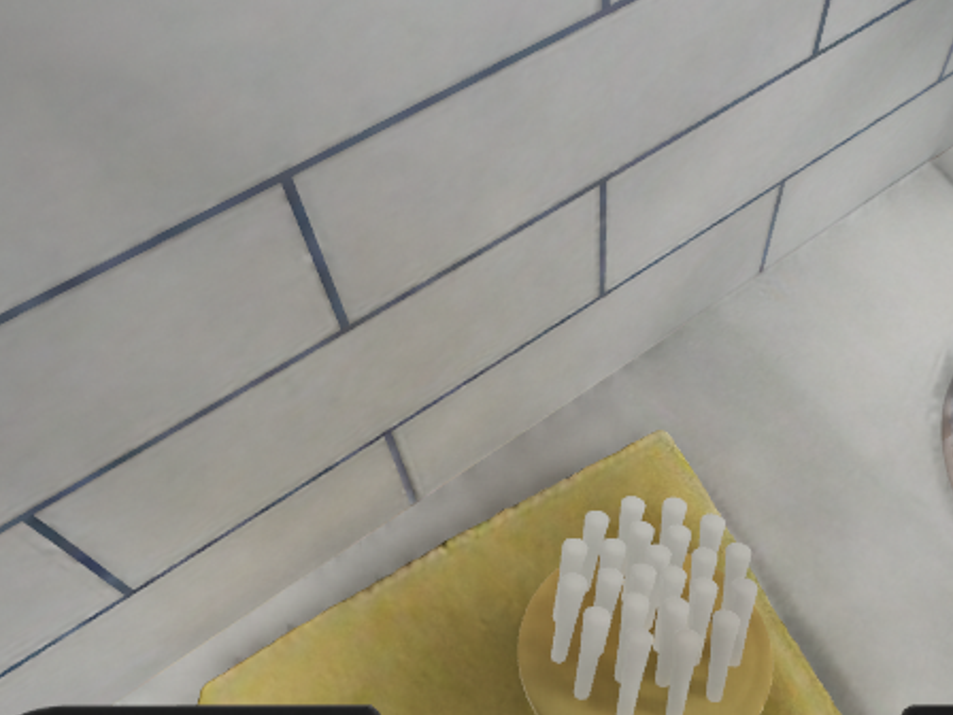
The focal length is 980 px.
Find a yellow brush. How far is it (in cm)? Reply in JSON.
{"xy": [647, 635], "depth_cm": 13.8}
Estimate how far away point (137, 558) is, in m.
0.159
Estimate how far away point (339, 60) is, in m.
0.114
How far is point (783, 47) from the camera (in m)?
0.176
